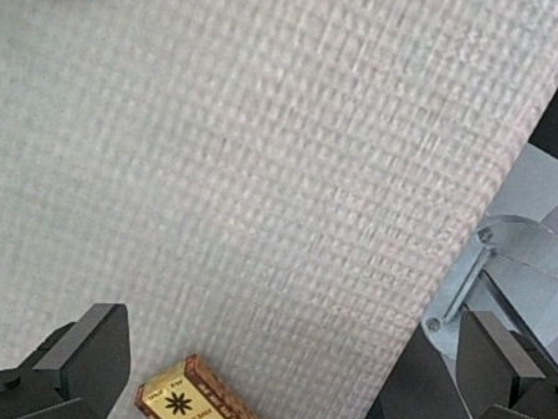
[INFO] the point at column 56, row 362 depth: 0.113 metres
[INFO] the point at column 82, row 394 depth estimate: 0.118 metres
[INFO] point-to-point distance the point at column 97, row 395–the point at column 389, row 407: 0.637 metres
